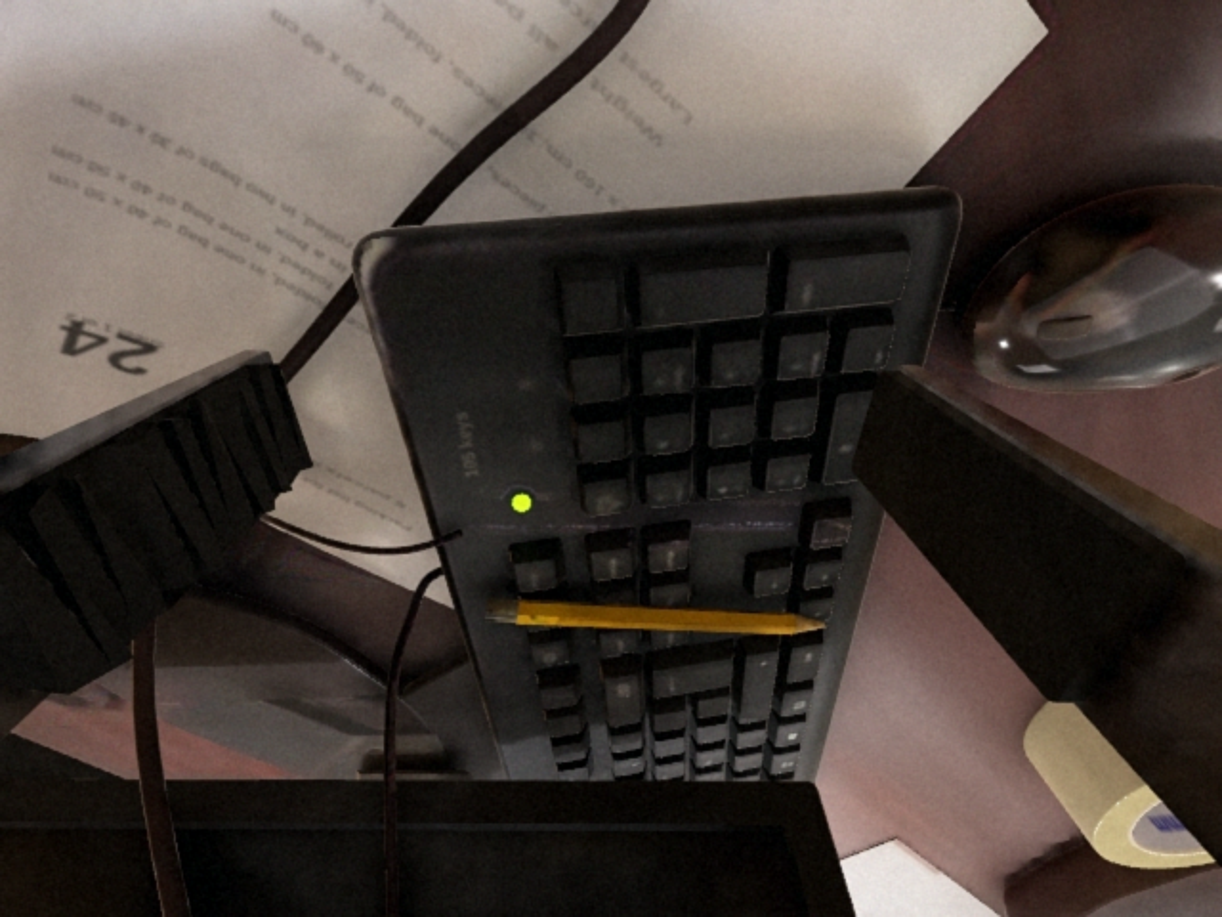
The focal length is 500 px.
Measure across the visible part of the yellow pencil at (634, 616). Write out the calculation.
True span ≈ 12.5 cm
Endpoints: (486, 610), (828, 624)
Span in pixels = sqrt((828 - 486)^2 + (624 - 610)^2) = 342 px
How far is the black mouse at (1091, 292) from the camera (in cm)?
14.9
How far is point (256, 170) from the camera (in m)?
0.141
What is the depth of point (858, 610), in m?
0.211
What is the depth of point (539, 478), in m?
0.154
